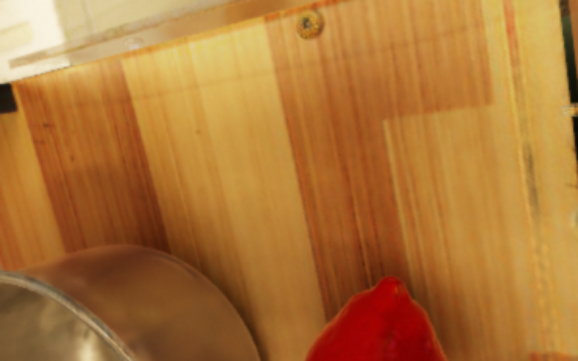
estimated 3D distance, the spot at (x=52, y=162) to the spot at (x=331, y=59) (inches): 5.1
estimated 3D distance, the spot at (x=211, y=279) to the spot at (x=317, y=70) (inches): 3.4
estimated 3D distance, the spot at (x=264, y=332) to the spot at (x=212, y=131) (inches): 2.8
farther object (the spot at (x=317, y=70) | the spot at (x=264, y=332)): spot at (x=264, y=332)
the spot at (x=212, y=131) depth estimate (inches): 5.5
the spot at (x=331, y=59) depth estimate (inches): 4.4
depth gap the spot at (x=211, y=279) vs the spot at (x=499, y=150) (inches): 2.4
